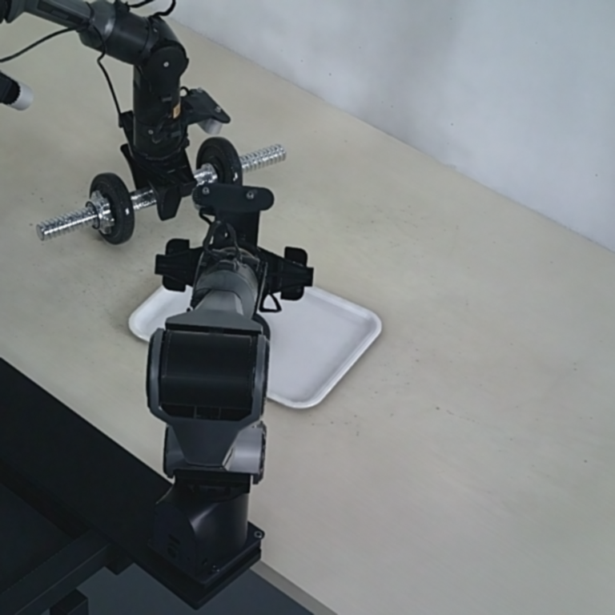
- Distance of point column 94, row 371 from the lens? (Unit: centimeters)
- Its depth is about 195 cm.
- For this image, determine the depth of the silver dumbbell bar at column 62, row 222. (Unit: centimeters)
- Around 206 cm.
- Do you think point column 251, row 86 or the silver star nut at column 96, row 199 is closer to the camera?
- The silver star nut at column 96, row 199.
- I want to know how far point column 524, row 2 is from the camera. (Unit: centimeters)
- Looks like 208 cm.
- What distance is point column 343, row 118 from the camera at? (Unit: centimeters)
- 237 cm, roughly.
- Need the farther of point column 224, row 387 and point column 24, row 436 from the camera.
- I'd go with point column 24, row 436.
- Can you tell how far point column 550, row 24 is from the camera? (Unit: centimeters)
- About 207 cm from the camera.
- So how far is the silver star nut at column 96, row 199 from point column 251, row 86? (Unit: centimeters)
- That's roughly 42 cm.
